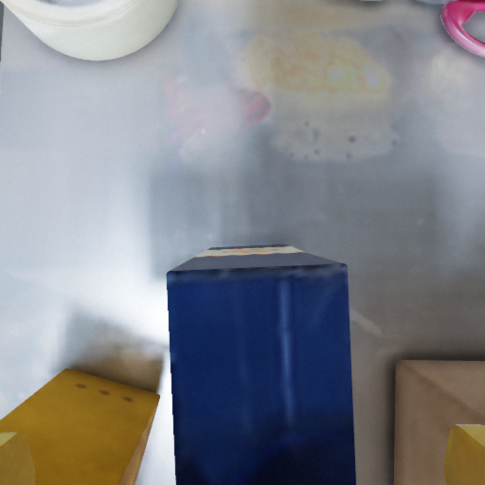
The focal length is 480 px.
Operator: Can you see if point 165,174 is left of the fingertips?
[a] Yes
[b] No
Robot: a
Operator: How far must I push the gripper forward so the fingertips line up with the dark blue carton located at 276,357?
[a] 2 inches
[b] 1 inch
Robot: b
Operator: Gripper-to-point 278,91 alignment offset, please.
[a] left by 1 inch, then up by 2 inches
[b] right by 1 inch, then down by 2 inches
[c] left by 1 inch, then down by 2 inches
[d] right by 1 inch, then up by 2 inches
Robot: d
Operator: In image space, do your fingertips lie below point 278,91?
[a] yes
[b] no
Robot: a
